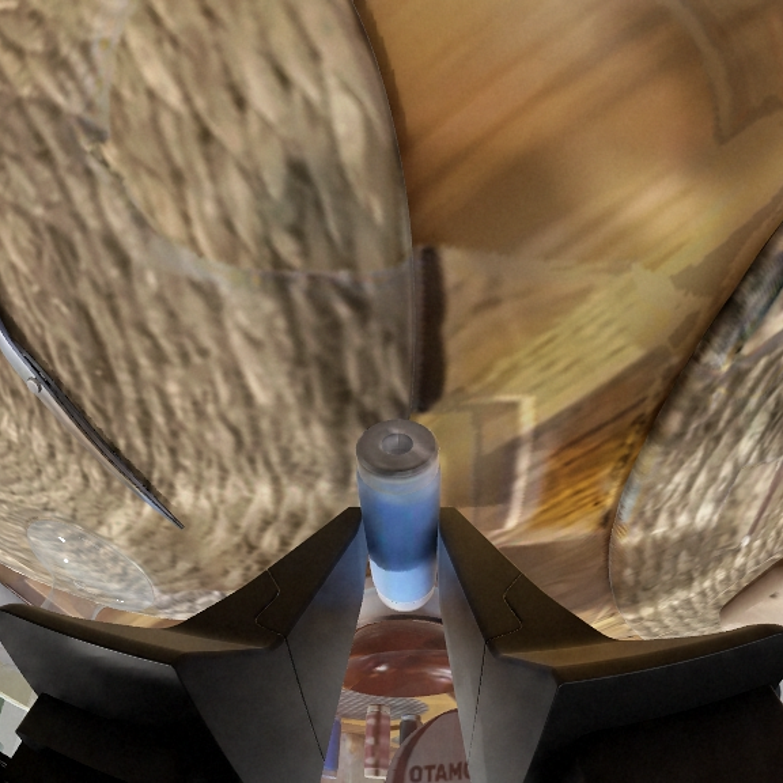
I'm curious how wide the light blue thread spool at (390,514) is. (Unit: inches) 0.6 in, roughly.
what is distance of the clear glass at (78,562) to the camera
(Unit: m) It's about 0.144 m away.
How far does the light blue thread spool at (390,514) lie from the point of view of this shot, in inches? It's roughly 3.3 in from the lens.
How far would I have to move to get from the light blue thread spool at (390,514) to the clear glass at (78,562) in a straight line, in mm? Approximately 158 mm.
